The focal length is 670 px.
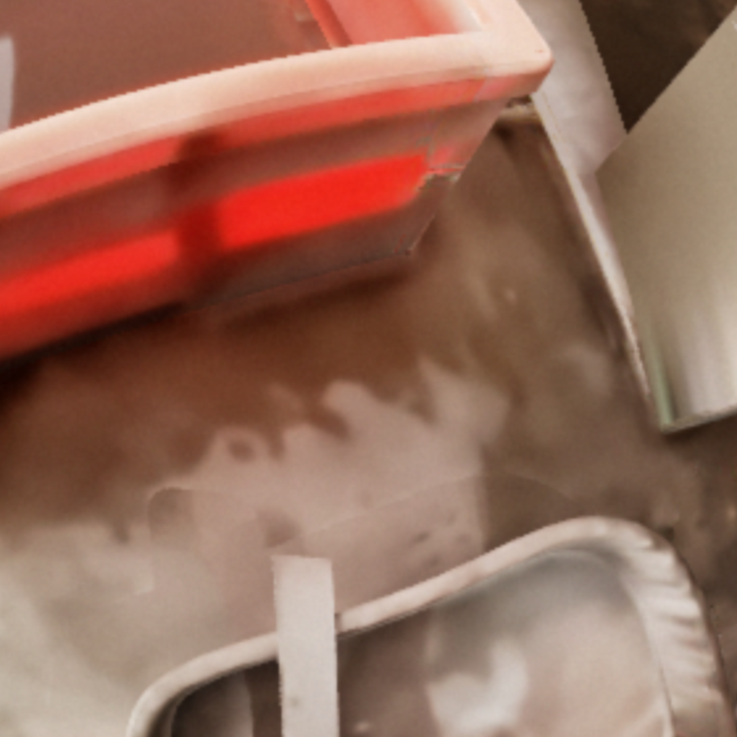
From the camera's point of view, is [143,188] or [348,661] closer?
[143,188]

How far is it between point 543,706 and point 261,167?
0.664 ft

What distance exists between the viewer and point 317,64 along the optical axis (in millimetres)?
146

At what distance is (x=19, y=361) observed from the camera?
9.19 inches

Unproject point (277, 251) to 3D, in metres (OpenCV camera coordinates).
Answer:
(-0.031, -0.041, 0.232)

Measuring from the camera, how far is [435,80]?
0.153 m

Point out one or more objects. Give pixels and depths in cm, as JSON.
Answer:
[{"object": "flat grey strip", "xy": [311, 619], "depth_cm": 18.4}, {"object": "red crate", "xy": [103, 90], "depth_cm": 21.6}]

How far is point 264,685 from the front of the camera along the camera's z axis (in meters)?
0.201

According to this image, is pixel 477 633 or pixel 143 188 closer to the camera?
pixel 143 188

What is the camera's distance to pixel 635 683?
0.741 ft

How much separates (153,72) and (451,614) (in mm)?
220

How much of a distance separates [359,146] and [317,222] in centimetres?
4.4

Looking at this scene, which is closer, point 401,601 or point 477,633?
point 401,601

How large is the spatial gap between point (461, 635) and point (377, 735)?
4.5cm

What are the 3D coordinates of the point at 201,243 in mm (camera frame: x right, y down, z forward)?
(-51, -40, 203)

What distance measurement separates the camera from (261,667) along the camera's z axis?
0.203 m

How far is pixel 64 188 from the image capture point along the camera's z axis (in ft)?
0.450

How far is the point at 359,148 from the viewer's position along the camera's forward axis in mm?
182
